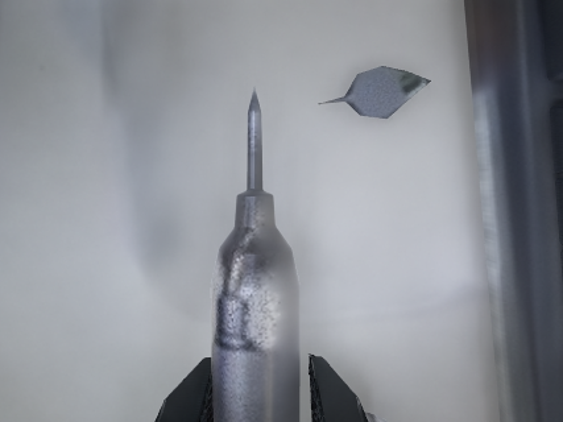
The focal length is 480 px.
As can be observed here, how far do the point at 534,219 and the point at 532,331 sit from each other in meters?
0.030

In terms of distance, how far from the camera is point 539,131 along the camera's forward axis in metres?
0.128

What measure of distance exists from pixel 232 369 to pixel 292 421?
18 mm

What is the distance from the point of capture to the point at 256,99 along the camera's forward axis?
0.340 feet

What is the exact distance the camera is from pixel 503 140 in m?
0.129

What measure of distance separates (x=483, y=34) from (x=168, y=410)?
0.118 metres

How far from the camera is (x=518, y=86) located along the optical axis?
12.8cm

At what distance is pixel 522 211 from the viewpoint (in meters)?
0.130

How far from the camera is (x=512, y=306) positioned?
13.2 cm

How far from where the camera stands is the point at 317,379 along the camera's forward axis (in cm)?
10.1

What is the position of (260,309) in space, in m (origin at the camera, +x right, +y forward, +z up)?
(-0.004, 0.097, -0.020)

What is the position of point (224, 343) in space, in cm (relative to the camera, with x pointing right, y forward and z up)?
(-1.2, 9.9, -2.7)

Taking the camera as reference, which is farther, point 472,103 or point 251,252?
point 472,103

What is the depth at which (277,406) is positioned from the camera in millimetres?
99

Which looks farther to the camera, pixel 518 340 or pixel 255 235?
pixel 518 340

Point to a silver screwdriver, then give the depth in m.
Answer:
(255,377), 0.097 m
